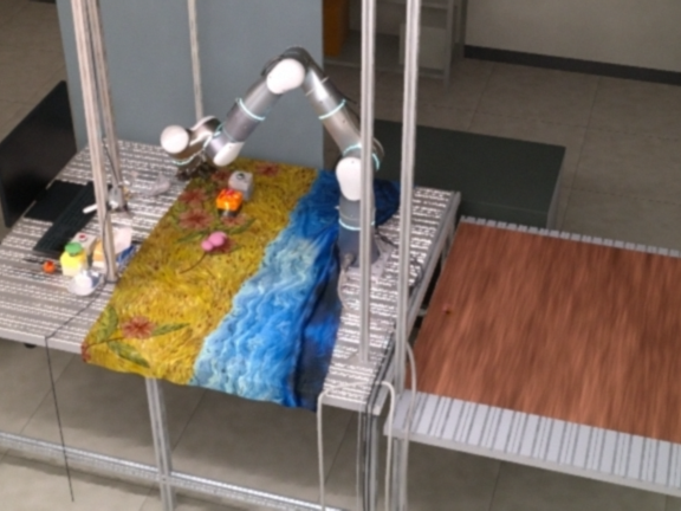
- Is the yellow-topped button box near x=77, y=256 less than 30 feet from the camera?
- Yes.
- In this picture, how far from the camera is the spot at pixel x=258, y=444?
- 15.1 feet.
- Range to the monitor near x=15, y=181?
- 14.2 feet.
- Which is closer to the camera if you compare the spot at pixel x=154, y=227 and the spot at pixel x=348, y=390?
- The spot at pixel x=348, y=390.
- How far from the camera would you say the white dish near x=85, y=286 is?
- 13.6 feet.
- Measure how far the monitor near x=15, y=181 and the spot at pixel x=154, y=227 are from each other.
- 1.7 feet.
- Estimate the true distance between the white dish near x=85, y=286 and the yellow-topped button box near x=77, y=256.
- 0.4 feet.
